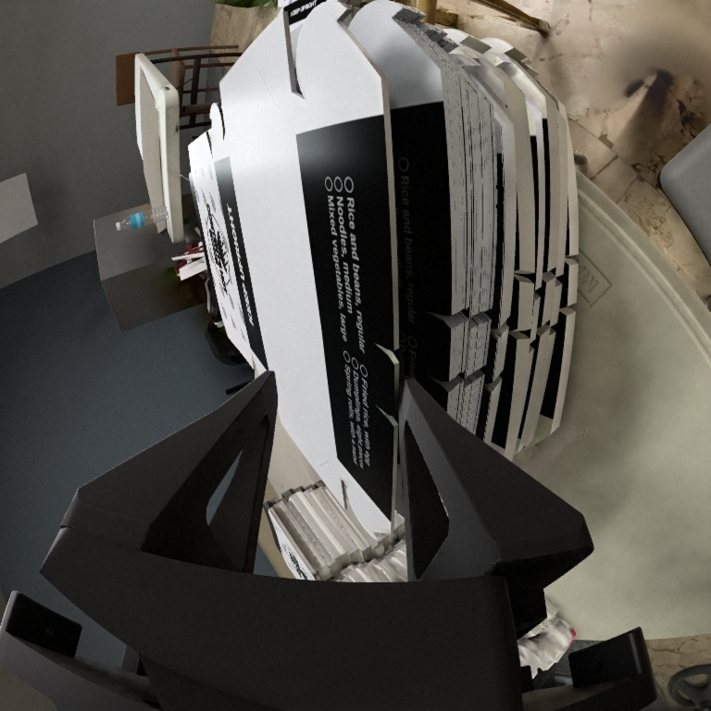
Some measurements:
(1) For this image, determine the depth of the flattened cardboard box at 274,517. (in metres)
Solution: 0.325 metres.
(2) how far the flattened cardboard box at 274,517 from the clear water bottle at 161,212
(in metres)
Solution: 1.212 metres.
(3) What's the depth of the clear water bottle at 161,212 in this frame in metres?
Solution: 1.096 metres.
(4) how far away is point 464,140 from the camera in this shot
(in metres)
Solution: 0.086 metres.
(5) Find the distance between point 515,311 and the camera. (in metres)
Solution: 0.138 metres.
(6) How far apart are point 434,192 and point 493,215 in real space, point to point in metres?
Solution: 0.028 metres.
(7) In this picture, how far from the camera is point 434,192 in metres?
Solution: 0.094 metres.
